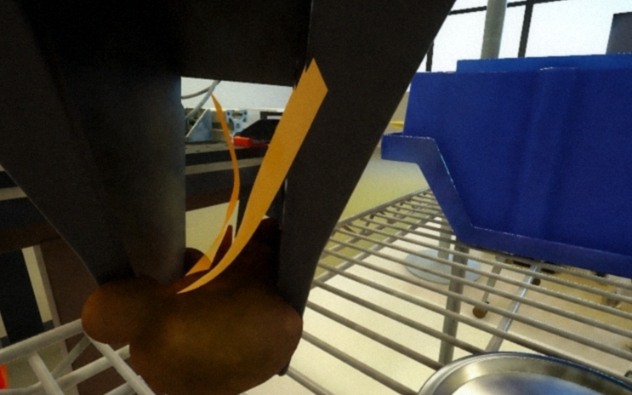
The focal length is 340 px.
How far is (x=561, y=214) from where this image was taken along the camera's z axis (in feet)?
0.71

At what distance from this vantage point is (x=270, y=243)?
3.58 inches

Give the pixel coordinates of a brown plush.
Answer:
[178,339]

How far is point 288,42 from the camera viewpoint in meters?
0.09

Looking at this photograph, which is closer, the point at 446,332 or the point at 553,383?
the point at 553,383

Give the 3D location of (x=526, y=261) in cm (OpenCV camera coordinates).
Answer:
(15.1, 4.5, 22.7)

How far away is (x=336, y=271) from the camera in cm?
21.7

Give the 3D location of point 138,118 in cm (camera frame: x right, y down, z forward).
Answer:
(-3.2, -1.4, 6.6)

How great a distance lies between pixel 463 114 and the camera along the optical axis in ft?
0.82

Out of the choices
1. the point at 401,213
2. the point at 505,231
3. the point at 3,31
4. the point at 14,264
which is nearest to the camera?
the point at 3,31

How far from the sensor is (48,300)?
0.36 m

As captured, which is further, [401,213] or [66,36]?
[401,213]

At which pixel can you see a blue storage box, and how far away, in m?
(612,171), 0.199 m

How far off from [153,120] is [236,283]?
1.50 inches

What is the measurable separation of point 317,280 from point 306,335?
0.05 meters

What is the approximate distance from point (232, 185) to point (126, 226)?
0.963 feet

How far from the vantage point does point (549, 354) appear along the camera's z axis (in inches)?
5.44

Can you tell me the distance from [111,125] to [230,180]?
294mm

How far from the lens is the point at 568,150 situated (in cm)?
21.2
